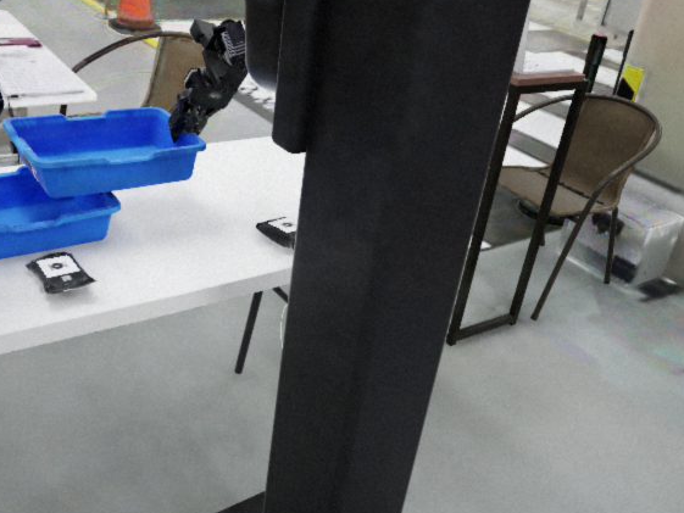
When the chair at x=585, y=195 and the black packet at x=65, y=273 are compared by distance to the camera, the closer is the black packet.
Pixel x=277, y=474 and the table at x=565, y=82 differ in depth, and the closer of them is pixel x=277, y=474.
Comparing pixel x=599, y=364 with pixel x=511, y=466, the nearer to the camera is pixel x=511, y=466.
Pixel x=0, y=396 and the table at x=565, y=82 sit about 1.9 m from each other.
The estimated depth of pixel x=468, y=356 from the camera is 2.5 m.
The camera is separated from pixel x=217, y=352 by 2.4 m.
